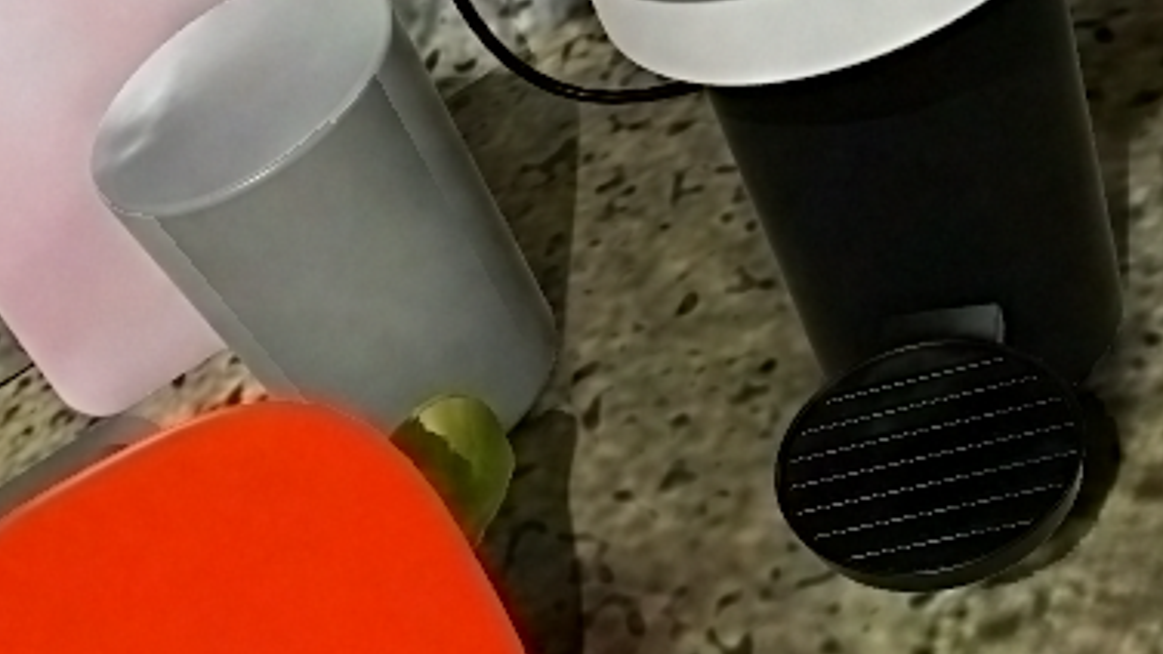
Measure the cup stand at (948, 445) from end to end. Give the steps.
Real span ≈ 9.4 cm
Edge pixels: (827, 567), (1036, 358)
Span in pixels = √((1036 − 827)² + (567 − 358)²) = 296 px
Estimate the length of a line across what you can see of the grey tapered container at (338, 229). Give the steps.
Real span ≈ 12.3 cm
Edge pixels: (194, 305), (473, 160)
Span in pixels = √((473 − 194)² + (305 − 160)²) = 314 px
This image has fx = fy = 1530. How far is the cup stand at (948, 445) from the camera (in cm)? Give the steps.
Distance = focal length × real span ÷ span in pixels = 1530 × 9.4 ÷ 296 = 48.6 cm
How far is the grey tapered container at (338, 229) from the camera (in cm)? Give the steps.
Distance = focal length × real span ÷ span in pixels = 1530 × 12.3 ÷ 314 = 59.9 cm
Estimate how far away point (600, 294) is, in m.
0.683
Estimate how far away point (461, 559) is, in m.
0.503
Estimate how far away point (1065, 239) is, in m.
0.488
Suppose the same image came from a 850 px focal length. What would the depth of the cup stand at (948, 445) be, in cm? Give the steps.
Distance = focal length × real span ÷ span in pixels = 850 × 9.4 ÷ 296 = 27.0 cm
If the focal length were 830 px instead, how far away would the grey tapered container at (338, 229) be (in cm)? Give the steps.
Distance = focal length × real span ÷ span in pixels = 830 × 12.3 ÷ 314 = 32.5 cm
